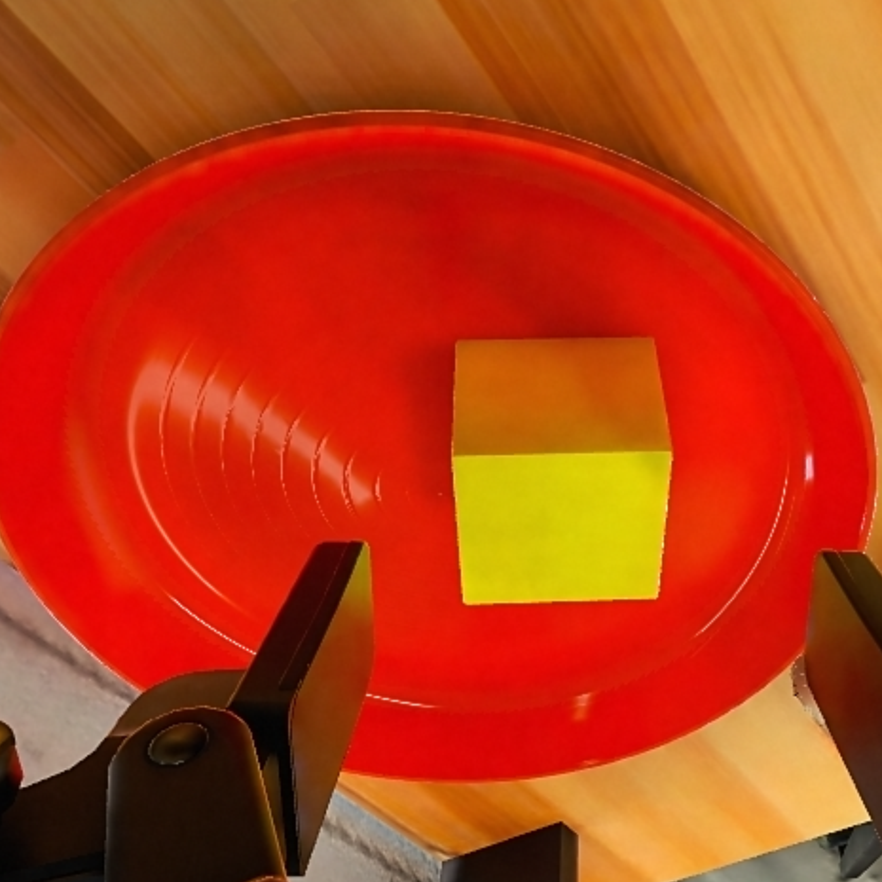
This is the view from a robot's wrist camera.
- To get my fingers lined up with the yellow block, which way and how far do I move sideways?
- The lateral move that lines the hand up with the yellow block is 2 mm right.
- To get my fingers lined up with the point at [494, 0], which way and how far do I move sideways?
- The lateral move that lines the hand up with the point at [494, 0] is 15 mm left.
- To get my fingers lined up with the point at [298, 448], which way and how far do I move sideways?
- The lateral move that lines the hand up with the point at [298, 448] is 62 mm left.
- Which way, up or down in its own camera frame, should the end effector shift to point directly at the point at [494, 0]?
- Going by the hand-eye camera, the hand must shift toward the point at [494, 0] up.
